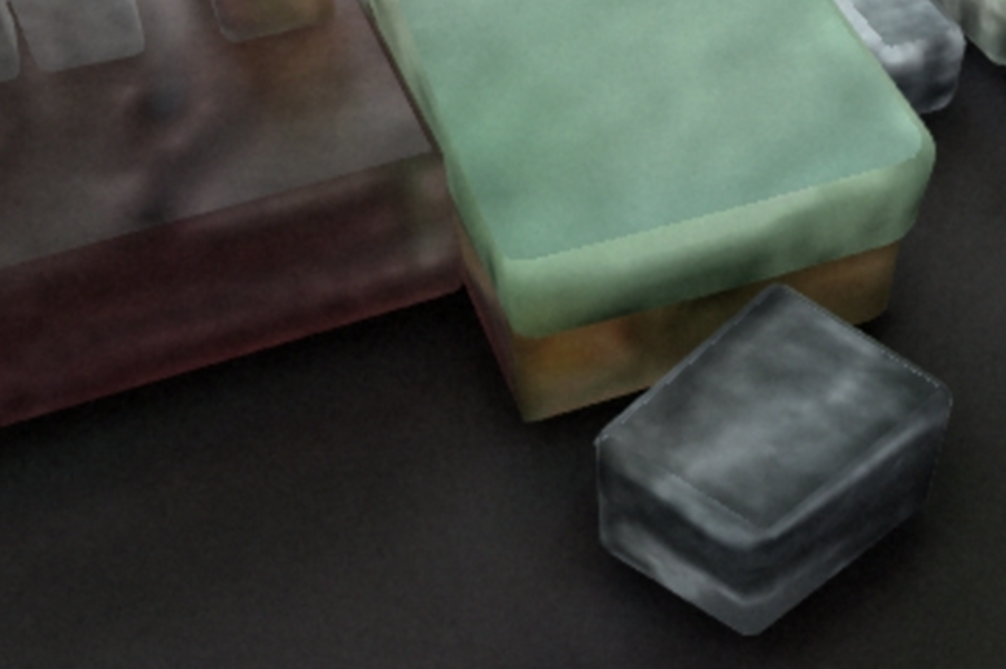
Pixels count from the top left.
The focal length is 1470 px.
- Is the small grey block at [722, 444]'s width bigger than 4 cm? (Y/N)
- Y
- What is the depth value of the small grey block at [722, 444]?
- 24.0 cm, roughly.
